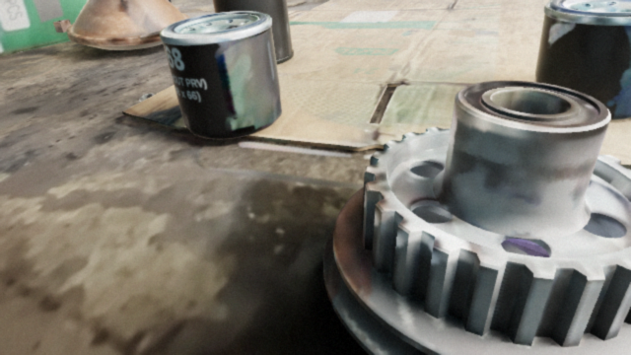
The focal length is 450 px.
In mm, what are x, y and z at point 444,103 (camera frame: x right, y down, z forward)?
(85, -49, 294)

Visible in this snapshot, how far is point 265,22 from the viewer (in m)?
0.261

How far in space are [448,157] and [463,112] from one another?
0.018 metres

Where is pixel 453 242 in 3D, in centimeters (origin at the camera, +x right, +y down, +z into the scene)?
(3.4, 1.6, 11.1)

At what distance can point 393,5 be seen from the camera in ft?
1.977

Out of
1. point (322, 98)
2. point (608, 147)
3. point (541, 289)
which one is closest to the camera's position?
point (541, 289)

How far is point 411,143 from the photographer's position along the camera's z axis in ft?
0.534

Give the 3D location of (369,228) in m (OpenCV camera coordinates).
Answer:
(0.017, 0.016, 0.140)

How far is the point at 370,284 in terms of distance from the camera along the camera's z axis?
0.131m

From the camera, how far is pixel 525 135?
11.1 centimetres

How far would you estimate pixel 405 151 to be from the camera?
0.529 feet

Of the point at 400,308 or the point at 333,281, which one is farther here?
the point at 333,281

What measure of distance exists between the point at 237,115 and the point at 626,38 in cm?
21.1

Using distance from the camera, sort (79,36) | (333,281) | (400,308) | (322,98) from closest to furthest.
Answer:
(400,308) < (333,281) < (322,98) < (79,36)

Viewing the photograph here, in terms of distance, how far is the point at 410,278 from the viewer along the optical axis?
0.123m

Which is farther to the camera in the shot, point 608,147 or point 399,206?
point 608,147

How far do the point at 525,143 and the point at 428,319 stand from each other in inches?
2.05

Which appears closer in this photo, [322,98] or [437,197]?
[437,197]

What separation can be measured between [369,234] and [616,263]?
2.56 inches

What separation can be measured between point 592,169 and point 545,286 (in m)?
0.039

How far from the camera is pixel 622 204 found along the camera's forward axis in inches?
5.30

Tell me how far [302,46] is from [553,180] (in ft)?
1.235

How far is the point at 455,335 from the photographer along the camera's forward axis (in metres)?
0.114
